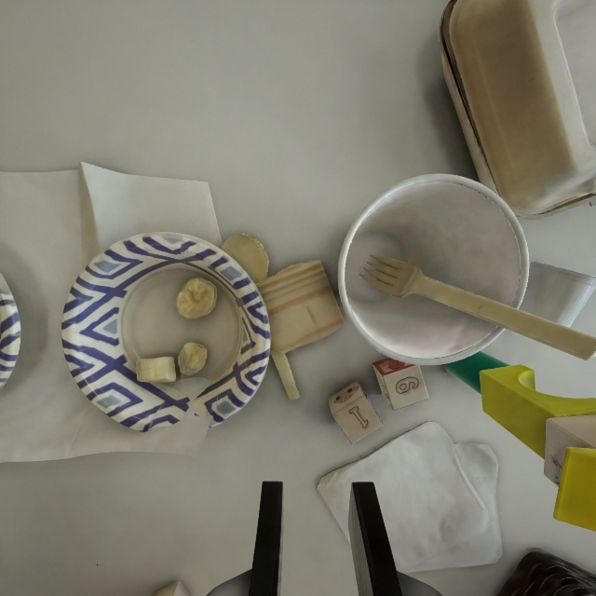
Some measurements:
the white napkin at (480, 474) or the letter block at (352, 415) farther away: The white napkin
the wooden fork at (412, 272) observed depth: 8.2 inches
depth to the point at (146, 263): 9.1 inches
